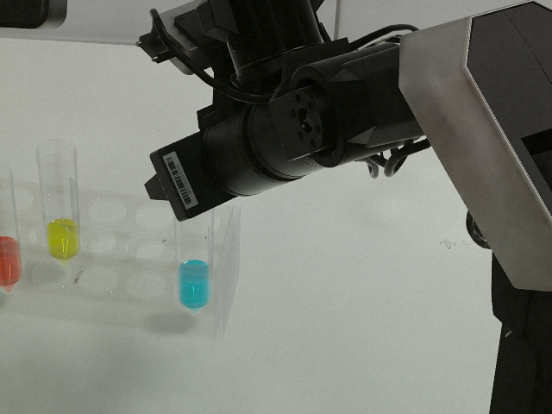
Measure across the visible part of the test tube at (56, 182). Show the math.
Physical size ≈ 5.9 cm
Endpoints: (56, 138), (57, 214)
Apparent size = √((57 − 56)² + (214 − 138)²) = 76 px
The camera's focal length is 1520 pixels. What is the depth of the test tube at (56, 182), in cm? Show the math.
Distance from the camera = focal length × physical size ÷ apparent size = 1520 × 5.9 ÷ 76 = 118.0 cm
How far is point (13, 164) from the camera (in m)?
1.324
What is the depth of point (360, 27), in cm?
145.1
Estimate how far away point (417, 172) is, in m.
1.333
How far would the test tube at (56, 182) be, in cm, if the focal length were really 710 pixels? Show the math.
Distance from the camera = focal length × physical size ÷ apparent size = 710 × 5.9 ÷ 76 = 55.1 cm
